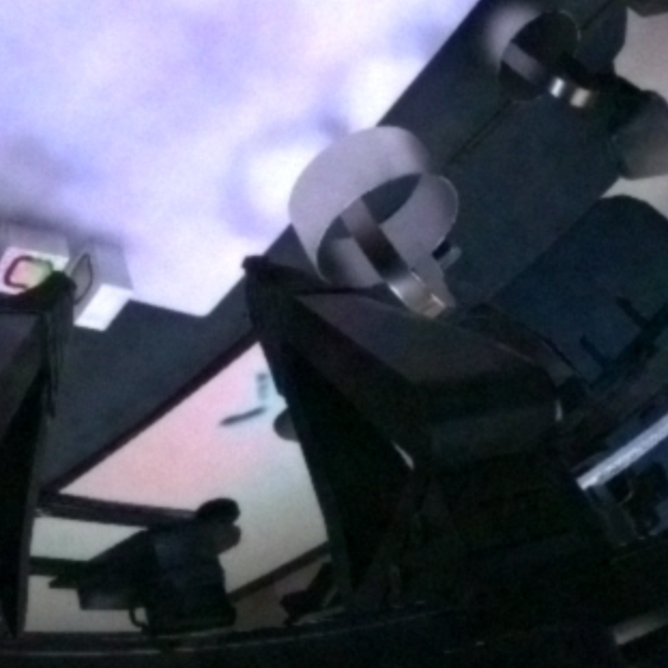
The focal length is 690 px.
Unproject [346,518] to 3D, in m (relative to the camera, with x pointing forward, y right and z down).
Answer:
(0.116, 0.003, 0.031)

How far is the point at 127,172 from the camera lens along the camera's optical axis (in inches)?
13.77

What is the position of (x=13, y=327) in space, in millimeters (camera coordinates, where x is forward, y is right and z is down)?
(105, -52, 0)

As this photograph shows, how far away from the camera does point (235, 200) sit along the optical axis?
1.316ft

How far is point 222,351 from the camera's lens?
0.533m

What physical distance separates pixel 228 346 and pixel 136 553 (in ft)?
1.236

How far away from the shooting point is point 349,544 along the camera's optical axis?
0.115 meters

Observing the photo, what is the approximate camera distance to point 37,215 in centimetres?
34.6

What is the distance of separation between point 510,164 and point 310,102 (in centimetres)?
48.7

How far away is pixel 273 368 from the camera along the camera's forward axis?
0.139 metres

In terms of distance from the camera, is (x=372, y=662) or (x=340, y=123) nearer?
(x=372, y=662)

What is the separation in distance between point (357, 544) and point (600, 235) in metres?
0.974

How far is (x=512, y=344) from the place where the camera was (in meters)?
0.287

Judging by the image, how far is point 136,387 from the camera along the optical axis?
53.2 cm

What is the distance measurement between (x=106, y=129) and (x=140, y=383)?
0.255 meters

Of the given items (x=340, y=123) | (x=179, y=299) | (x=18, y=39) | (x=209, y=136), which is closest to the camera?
(x=18, y=39)

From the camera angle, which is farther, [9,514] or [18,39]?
[18,39]
